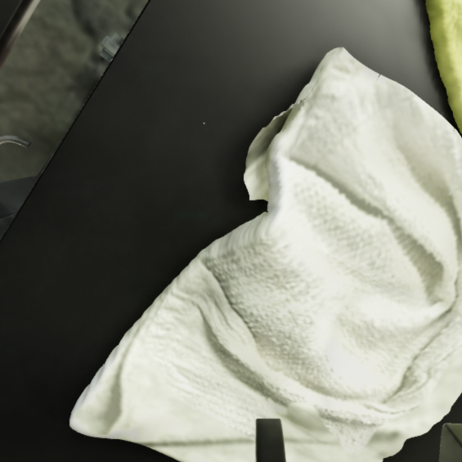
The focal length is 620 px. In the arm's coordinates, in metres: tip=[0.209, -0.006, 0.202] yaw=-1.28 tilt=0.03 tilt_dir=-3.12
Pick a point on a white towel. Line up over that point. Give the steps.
White towel: at (410, 236)
Where the gripper would land: (304, 297)
Offset right in the image ≈ 0.056 m
Offset up in the image ≈ 0.034 m
Image right, in the arm's axes = (cos(yaw), sin(yaw)) = (cos(-1.28), sin(-1.28)) = (0.287, -0.958)
Image up, in the arm's axes = (-sin(yaw), cos(yaw)) = (0.958, 0.287)
Move = offset right * image right + offset up * image up = 0.056 * (0.287, -0.958) + 0.034 * (0.958, 0.287) = (0.049, -0.044) m
New position = tip + move = (0.209, -0.006) + (0.049, -0.044) = (0.258, -0.050) m
Distance to move = sqrt(0.049^2 + (-0.044)^2) = 0.066 m
Lined up already (within 0.02 m)? 0.066 >= 0.02, so no
